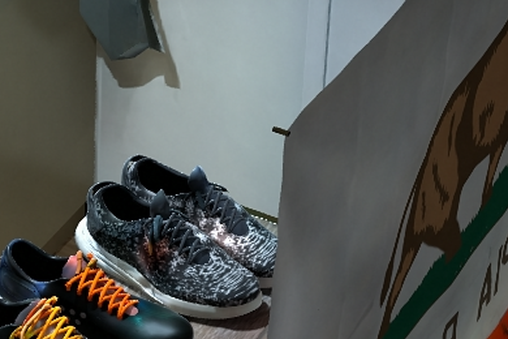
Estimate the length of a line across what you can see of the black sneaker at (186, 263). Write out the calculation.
Real span ≈ 28.6 cm
Endpoints: (87, 203), (257, 307)
Span in pixels = √((257 − 87)² + (307 − 203)²) = 199 px
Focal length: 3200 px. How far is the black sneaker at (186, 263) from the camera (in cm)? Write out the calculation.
Distance = focal length × real span ÷ span in pixels = 3200 × 28.6 ÷ 199 = 459.9 cm
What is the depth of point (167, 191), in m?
4.611
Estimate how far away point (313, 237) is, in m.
3.384
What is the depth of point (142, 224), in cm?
444.6
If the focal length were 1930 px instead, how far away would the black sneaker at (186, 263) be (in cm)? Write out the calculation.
Distance = focal length × real span ÷ span in pixels = 1930 × 28.6 ÷ 199 = 277.4 cm
